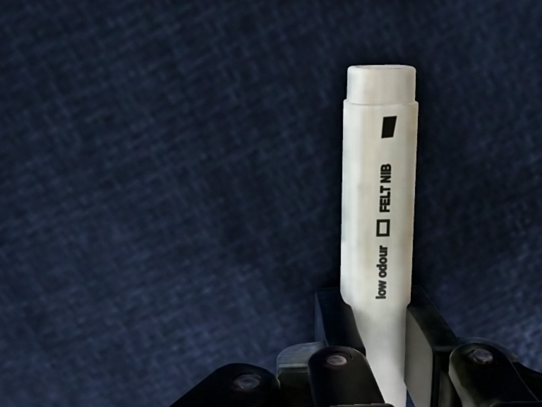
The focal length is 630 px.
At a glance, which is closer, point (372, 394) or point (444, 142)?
point (372, 394)

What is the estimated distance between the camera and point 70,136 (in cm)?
15.6

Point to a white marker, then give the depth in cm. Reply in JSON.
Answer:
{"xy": [364, 261], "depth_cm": 15.0}

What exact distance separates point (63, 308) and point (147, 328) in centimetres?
2.3

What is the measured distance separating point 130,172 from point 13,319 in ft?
0.17

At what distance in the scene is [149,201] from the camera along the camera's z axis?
0.16 metres

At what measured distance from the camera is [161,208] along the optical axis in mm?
162

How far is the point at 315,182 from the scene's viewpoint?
162 millimetres

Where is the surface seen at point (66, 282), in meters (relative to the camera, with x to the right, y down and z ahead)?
(-0.054, 0.021, 0.167)

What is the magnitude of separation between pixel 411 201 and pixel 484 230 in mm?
32

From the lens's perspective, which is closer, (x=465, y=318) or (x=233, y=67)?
(x=233, y=67)

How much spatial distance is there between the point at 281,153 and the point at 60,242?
62mm

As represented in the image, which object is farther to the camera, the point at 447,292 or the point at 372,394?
the point at 447,292

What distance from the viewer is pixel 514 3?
15.2 cm

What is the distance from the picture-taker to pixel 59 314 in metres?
0.17

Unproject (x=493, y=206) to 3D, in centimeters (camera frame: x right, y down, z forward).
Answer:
(5.9, 0.1, 16.6)

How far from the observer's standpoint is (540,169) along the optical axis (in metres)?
0.16

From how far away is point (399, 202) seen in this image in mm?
146
